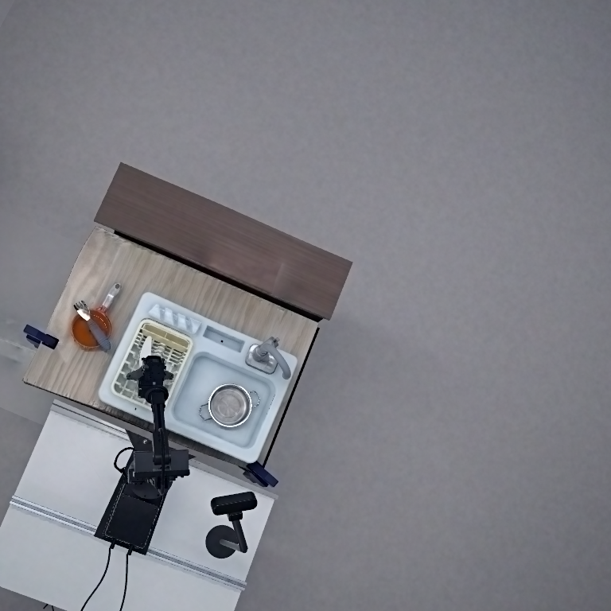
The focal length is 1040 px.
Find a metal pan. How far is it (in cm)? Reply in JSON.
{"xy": [227, 408], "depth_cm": 242.2}
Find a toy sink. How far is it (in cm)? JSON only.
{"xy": [201, 371], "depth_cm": 242.6}
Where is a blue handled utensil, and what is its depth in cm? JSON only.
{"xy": [92, 328], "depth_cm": 238.3}
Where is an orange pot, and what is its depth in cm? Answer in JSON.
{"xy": [99, 316], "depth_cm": 242.2}
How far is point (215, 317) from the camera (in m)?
2.483
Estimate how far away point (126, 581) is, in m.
2.282
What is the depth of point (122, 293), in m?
2.447
